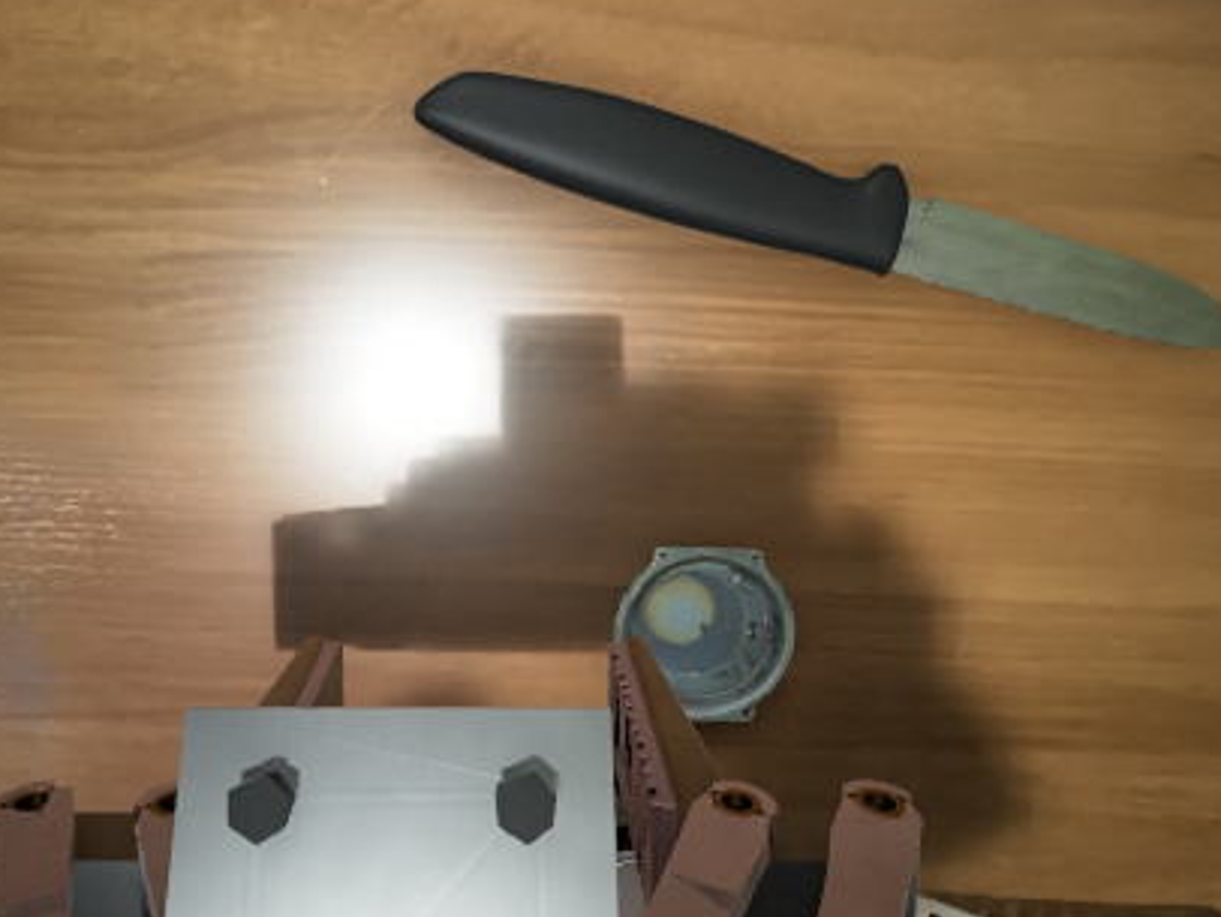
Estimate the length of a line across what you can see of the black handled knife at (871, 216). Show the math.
Actual size ≈ 19.2 cm
Opposite edges: (415, 102), (1220, 303)
Size in pixels = √((1220 − 415)² + (303 − 102)²) = 830 px
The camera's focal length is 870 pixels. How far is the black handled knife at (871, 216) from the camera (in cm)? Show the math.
Distance from the camera = focal length × actual size ÷ size in pixels = 870 × 19.2 ÷ 830 = 20.1 cm
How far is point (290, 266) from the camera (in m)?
0.206
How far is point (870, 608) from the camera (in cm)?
21.7
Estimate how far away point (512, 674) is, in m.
0.219
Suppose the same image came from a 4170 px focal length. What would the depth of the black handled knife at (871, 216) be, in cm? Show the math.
Distance from the camera = focal length × actual size ÷ size in pixels = 4170 × 19.2 ÷ 830 = 96.5 cm
